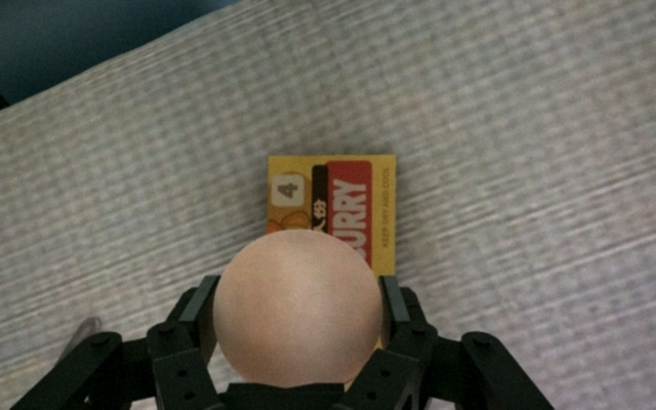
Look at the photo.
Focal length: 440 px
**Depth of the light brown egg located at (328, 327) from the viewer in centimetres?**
14.2 cm

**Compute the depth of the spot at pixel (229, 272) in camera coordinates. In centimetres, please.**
15.9 cm

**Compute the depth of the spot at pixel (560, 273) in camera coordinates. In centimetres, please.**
23.9 cm

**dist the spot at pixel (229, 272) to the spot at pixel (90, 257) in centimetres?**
16.3 cm

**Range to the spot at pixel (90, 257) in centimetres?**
27.6 cm

